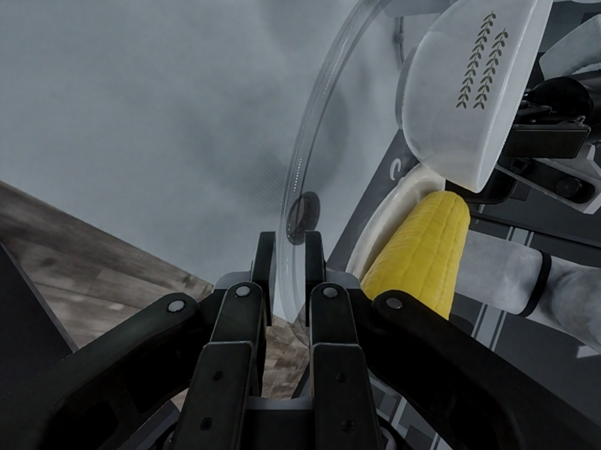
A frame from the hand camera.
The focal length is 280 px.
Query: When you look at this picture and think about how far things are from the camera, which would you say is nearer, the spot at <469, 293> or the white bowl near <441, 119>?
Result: The white bowl near <441, 119>
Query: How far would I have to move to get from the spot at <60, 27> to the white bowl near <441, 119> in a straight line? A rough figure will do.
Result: Approx. 17 centimetres
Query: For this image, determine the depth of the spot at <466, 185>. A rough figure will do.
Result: Approx. 14 centimetres
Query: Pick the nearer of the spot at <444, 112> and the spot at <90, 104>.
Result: The spot at <444, 112>
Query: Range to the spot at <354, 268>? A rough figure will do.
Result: Approx. 15 centimetres
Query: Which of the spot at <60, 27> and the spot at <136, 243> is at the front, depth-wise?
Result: The spot at <60, 27>
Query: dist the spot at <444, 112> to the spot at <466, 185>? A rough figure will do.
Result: Approx. 4 centimetres
